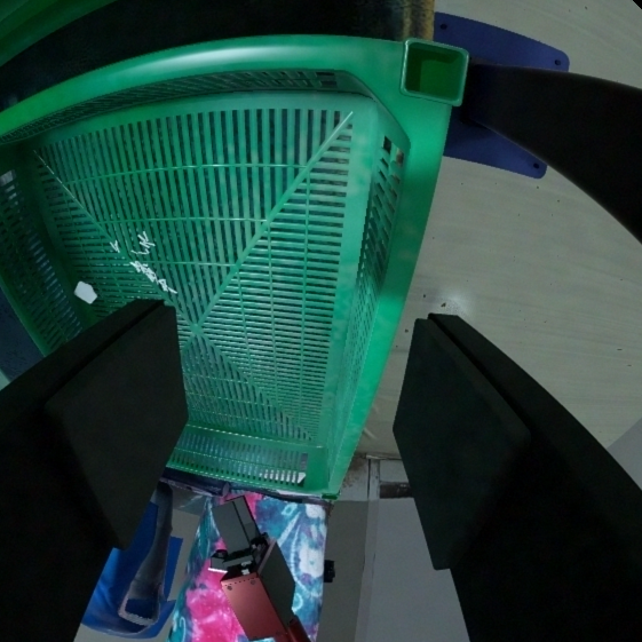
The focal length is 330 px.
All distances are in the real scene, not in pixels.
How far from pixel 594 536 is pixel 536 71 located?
66.3 cm

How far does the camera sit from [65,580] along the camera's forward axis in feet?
0.073

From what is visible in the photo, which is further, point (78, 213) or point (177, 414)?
point (78, 213)

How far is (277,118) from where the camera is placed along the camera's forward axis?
0.151 metres

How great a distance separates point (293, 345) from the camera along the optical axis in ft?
0.876

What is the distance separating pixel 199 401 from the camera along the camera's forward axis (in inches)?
13.77

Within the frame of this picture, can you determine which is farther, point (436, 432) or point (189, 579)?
point (189, 579)

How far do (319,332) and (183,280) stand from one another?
0.110 meters

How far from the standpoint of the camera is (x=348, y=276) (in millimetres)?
216

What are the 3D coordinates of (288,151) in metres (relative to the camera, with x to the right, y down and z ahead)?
(-0.016, -0.092, 0.163)

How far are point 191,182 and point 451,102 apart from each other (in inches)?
5.91

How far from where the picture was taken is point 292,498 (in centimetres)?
56.1

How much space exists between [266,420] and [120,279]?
216 millimetres

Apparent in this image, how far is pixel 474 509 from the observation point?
1.25 inches

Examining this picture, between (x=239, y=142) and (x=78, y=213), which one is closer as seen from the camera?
(x=239, y=142)

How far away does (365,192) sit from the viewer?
175 millimetres

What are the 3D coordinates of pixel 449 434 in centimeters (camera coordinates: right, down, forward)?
(1.8, 1.6, 4.2)

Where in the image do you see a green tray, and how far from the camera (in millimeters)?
[370, 298], 177 millimeters
